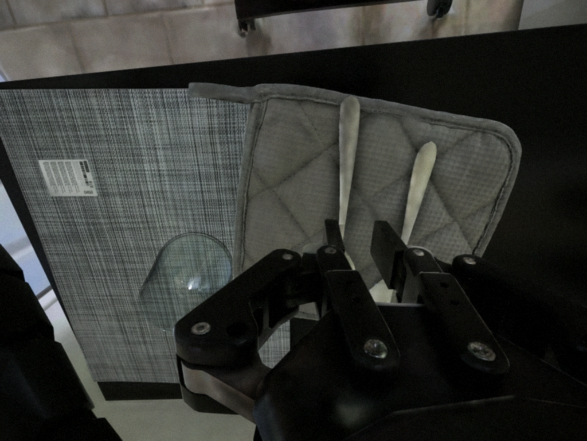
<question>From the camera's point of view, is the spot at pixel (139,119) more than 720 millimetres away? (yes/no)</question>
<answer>No.</answer>
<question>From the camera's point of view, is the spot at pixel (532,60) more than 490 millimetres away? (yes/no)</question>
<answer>No.</answer>
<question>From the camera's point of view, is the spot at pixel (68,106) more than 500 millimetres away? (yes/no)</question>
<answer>No.</answer>
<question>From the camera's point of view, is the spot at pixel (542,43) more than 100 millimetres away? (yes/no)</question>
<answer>Yes.</answer>
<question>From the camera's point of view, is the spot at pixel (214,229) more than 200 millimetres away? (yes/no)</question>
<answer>Yes.</answer>
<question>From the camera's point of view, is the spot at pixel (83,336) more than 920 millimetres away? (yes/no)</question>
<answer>No.</answer>
